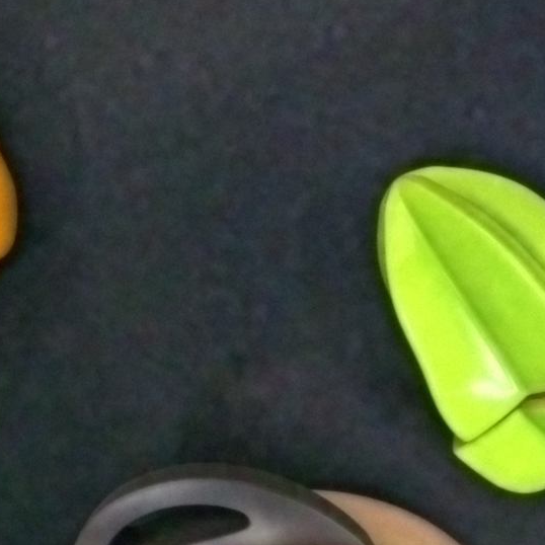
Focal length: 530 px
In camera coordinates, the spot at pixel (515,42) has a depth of 11.8cm.
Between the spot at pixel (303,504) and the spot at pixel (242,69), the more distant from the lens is the spot at pixel (242,69).
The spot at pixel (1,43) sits 12.5cm from the camera.
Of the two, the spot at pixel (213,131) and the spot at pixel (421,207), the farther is the spot at pixel (213,131).
